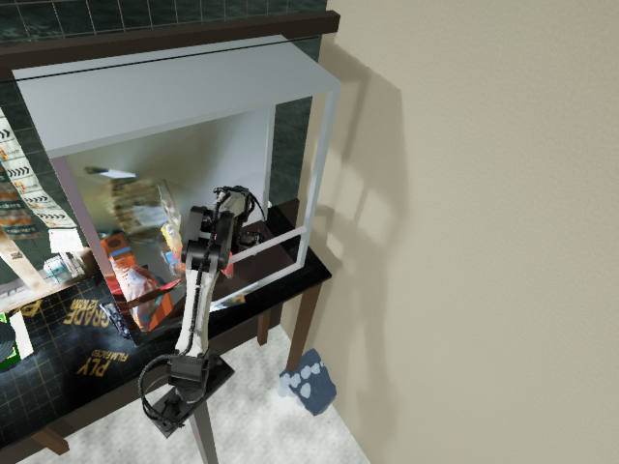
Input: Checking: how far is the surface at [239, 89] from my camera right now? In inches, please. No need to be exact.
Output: Its depth is about 28 inches.
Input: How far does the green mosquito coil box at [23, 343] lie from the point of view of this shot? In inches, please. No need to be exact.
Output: 38 inches, roughly.
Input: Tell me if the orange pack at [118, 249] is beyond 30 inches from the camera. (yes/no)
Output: yes
